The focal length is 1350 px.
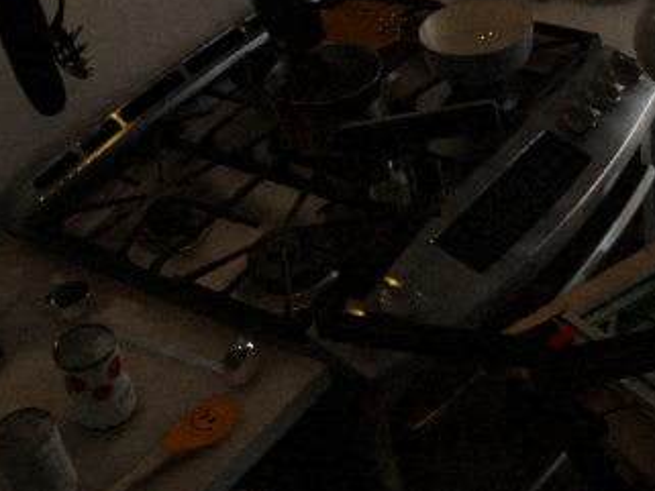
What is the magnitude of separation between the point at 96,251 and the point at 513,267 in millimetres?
578

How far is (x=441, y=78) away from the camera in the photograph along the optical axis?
6.748ft

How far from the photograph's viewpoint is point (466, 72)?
2013mm

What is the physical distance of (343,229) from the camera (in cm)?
194.8

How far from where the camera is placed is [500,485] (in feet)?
6.810

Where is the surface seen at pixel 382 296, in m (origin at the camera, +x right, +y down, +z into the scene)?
(0.070, 0.065, 1.712)

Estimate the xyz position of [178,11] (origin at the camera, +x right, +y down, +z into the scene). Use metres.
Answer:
(-0.244, -0.385, 2.228)

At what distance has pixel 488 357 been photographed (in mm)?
1308

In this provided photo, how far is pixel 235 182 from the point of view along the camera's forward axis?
2.093m

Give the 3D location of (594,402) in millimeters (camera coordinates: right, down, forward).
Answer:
(315, 185, 1575)

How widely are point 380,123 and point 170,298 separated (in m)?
0.519

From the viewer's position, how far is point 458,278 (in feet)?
5.788

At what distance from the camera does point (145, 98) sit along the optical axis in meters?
2.168

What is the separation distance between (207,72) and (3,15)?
2.070ft

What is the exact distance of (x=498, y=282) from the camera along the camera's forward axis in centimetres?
176.7

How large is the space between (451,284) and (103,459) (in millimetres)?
497
